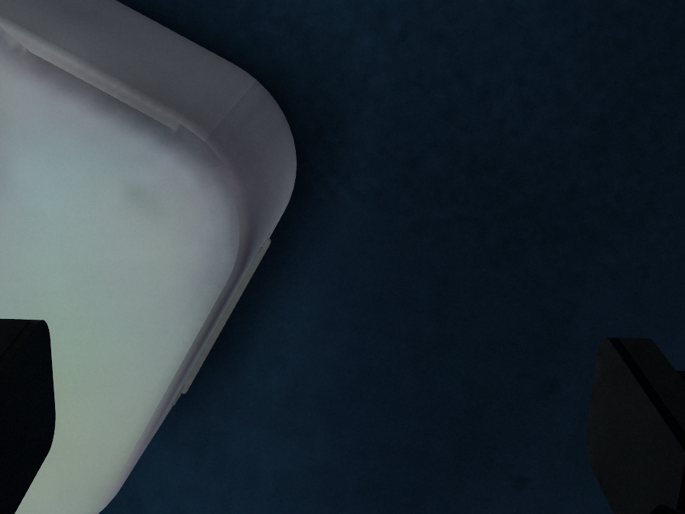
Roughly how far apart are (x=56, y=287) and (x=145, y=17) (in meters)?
0.112

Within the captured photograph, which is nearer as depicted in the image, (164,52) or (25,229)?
(25,229)

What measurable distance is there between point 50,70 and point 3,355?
13.2cm

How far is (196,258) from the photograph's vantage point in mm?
257

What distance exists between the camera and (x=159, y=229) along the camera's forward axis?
254mm

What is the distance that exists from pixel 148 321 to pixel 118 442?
0.134 feet

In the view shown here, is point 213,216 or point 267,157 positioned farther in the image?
point 267,157

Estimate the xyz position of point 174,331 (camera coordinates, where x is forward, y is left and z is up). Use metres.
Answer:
(0.265, 0.047, -0.021)

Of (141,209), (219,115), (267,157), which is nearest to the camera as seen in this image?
(141,209)

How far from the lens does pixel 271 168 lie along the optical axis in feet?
0.969

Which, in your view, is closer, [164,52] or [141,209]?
[141,209]

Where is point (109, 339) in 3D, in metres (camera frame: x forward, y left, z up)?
(0.266, 0.066, -0.024)

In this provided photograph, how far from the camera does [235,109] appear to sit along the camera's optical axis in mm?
289

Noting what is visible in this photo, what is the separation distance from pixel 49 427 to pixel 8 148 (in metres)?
0.123

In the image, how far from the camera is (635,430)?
0.417 feet

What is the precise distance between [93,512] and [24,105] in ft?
0.415

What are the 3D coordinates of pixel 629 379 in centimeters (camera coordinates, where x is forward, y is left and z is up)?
(13.0, -4.0, -1.7)

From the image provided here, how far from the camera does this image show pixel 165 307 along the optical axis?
0.861ft

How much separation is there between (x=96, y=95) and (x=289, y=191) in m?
0.104

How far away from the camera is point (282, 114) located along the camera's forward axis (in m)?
0.336

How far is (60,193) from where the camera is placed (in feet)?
0.824

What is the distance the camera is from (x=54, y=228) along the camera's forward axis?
0.835ft

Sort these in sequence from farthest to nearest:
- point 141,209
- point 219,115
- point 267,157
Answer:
1. point 267,157
2. point 219,115
3. point 141,209
